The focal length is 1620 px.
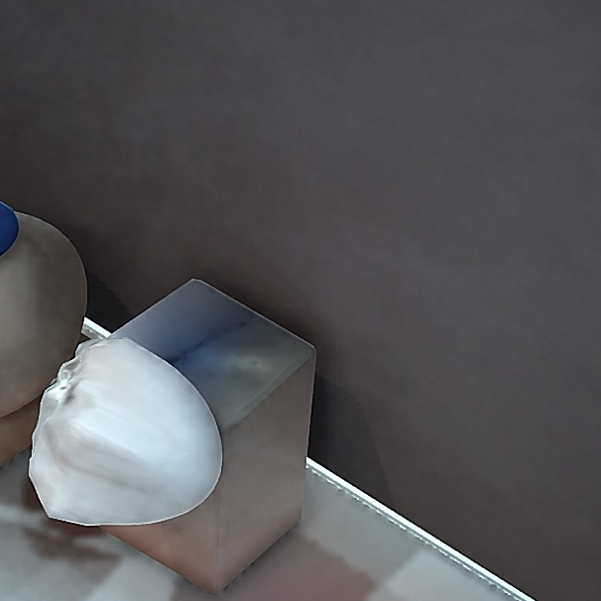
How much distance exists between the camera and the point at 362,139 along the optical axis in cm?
54.5

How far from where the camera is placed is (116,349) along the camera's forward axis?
553 mm

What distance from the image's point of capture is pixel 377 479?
24.93 inches

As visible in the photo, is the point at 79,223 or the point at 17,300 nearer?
the point at 17,300

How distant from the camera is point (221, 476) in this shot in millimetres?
581

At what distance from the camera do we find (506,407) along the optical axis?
0.56 m

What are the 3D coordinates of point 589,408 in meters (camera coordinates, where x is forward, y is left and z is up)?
(0.539, -0.096, -0.036)

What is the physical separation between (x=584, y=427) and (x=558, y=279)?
5.7 cm

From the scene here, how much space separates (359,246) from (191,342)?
0.07m

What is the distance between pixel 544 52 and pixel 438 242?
9.0cm

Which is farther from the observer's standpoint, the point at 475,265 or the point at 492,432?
the point at 492,432

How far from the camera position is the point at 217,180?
605 millimetres

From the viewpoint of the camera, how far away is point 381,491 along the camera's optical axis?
635 millimetres

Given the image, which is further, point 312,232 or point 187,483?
point 312,232

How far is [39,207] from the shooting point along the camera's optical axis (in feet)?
2.27

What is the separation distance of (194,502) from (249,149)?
0.13 metres

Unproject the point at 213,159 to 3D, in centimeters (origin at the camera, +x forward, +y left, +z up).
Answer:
(60.0, 3.2, 5.2)
